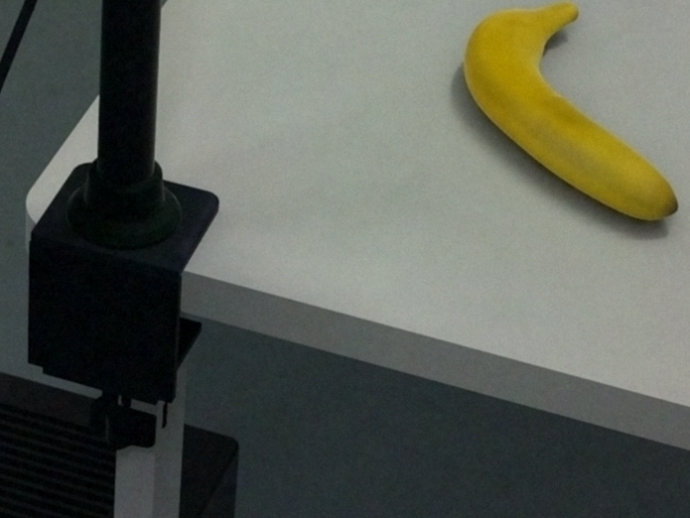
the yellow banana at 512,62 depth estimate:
1.4m
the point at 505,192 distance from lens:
1.4m
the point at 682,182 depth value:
1.4m
